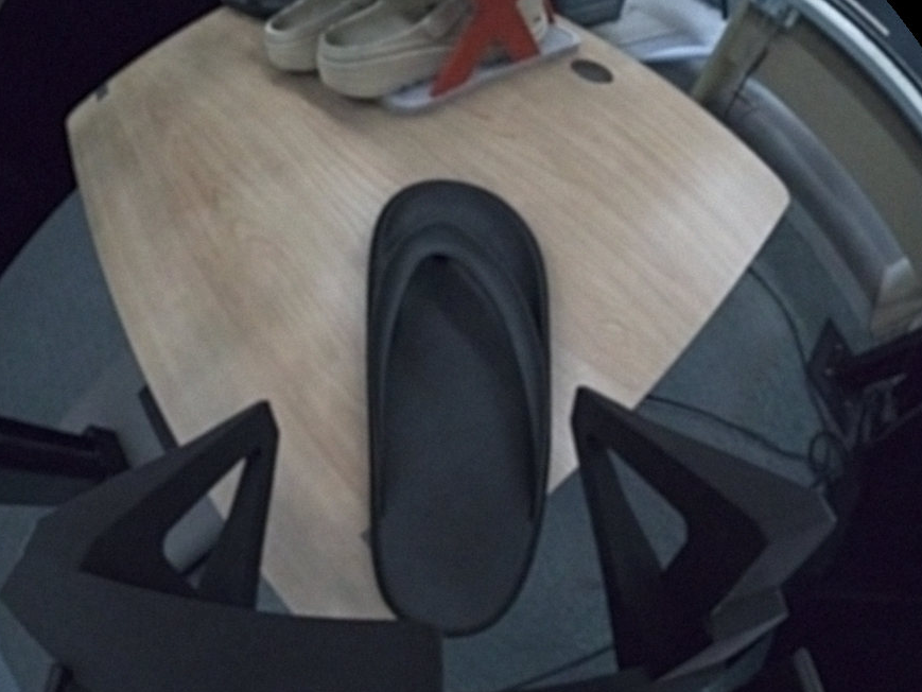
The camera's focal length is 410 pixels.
Distance from the end of the fingers to the black flip flop at pixel (463,468), please.
Answer: 10.7 cm
How much lateral travel brings the tool tip in line with point (708,239)?
Answer: 23.8 cm to the right
I'm aiming for point (492,104): left or right from here?
Answer: right
Lateral shift needed to align the end effector with point (596,148)?
Answer: 15.2 cm to the right
